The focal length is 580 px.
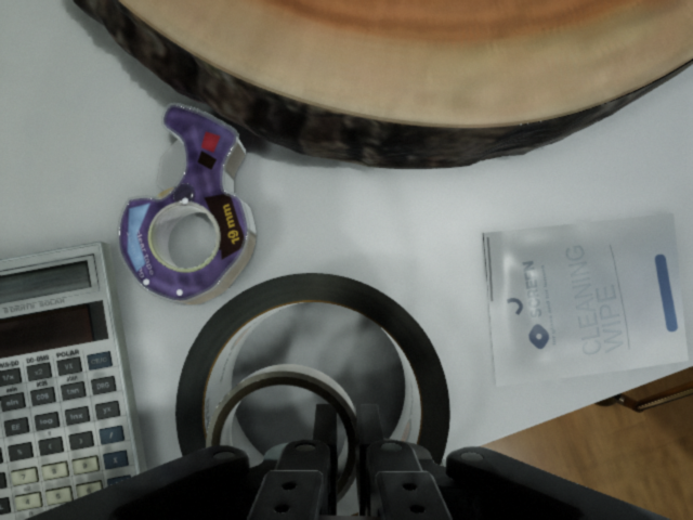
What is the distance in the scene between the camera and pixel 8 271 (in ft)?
0.804

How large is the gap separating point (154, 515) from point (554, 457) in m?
1.003

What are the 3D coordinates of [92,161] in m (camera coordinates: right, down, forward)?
(-0.114, -0.044, 0.258)

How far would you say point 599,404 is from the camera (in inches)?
37.43

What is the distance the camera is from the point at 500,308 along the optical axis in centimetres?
25.3

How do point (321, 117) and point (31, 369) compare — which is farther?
point (31, 369)

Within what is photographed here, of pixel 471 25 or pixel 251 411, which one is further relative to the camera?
pixel 251 411

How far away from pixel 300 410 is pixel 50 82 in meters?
0.185

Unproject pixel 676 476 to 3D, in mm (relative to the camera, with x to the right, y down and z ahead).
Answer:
(566, 371, 988)

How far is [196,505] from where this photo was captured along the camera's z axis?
0.136 meters

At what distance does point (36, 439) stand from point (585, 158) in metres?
0.267

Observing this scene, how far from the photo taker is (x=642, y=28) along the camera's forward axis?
0.636 ft

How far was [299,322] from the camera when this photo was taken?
0.255 meters

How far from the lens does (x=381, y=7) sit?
190 millimetres

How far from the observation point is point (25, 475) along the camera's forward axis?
240mm

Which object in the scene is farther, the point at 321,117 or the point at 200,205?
the point at 200,205

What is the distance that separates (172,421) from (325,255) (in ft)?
0.327
